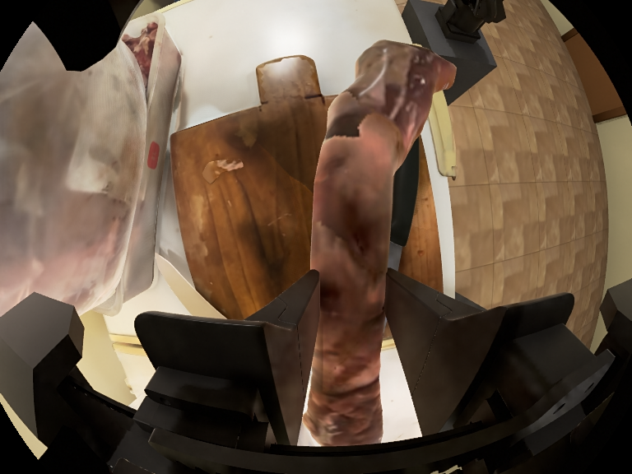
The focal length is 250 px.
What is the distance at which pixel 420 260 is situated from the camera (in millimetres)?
270

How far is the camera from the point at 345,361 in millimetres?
99

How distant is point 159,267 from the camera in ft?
0.881

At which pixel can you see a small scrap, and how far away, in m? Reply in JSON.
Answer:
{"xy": [211, 173], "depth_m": 0.257}

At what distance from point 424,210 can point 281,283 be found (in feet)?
0.603

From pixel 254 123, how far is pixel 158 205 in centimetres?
17.4

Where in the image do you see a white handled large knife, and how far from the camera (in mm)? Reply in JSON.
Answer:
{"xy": [186, 295], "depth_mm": 269}

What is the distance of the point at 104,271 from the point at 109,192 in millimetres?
64

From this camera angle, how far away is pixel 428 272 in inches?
10.67

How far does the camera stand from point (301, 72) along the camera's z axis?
0.811 feet

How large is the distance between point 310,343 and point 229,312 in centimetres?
23.0

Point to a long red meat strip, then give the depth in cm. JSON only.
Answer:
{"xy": [348, 415], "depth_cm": 10.2}

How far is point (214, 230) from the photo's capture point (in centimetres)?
26.5

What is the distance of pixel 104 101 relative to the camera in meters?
0.095

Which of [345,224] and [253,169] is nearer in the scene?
[345,224]

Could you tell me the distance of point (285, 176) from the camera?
0.850ft

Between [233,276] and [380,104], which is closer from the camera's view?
[380,104]

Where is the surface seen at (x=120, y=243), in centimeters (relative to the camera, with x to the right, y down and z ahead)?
(-16.6, 0.6, 16.2)

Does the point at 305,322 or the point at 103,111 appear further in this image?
the point at 103,111

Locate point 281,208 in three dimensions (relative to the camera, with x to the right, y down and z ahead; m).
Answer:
(-0.038, -0.031, 0.262)
